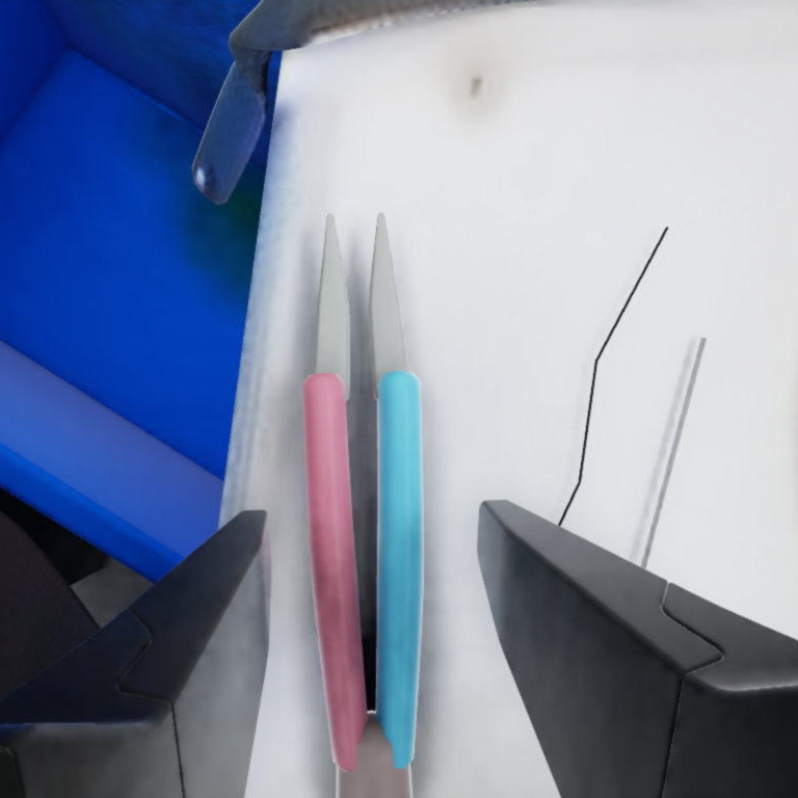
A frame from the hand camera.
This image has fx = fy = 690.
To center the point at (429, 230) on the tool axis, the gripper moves 1 cm right and 4 cm up.
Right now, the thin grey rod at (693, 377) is 7 cm from the gripper tips.
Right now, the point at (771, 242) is 9 cm from the gripper tips.
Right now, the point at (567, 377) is 5 cm from the gripper tips.
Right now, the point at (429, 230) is 6 cm from the gripper tips.
